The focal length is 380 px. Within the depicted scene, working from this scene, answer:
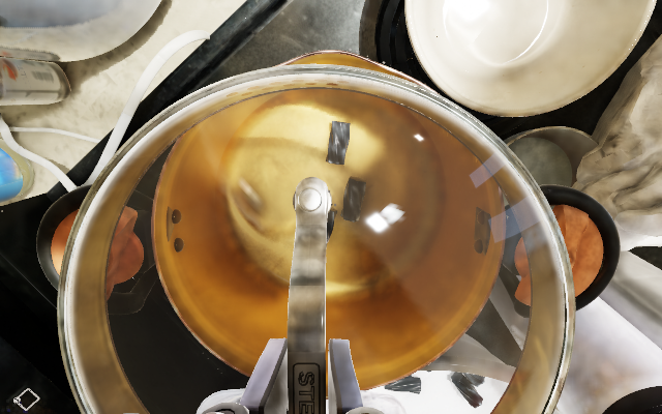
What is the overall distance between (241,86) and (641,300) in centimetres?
32.3

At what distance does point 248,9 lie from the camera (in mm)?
330

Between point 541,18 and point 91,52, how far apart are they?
393mm

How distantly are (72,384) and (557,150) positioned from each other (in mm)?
400

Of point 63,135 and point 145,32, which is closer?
point 145,32

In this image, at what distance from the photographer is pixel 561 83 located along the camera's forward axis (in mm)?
272

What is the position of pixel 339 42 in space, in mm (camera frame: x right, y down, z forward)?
(8, -149, 343)

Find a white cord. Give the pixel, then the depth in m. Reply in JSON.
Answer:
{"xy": [185, 40], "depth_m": 0.306}

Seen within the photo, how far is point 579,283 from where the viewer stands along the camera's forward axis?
232mm

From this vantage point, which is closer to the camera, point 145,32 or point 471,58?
point 471,58

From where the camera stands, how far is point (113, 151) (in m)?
0.337

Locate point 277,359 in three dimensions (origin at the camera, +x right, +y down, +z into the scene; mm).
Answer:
(-16, 47, 115)

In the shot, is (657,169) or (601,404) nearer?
(601,404)

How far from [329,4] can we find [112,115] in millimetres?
266

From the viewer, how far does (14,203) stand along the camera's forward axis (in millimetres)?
358

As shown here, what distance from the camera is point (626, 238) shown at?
0.913ft

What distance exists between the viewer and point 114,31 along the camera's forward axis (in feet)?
1.090

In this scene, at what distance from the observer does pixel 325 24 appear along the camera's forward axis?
1.114ft
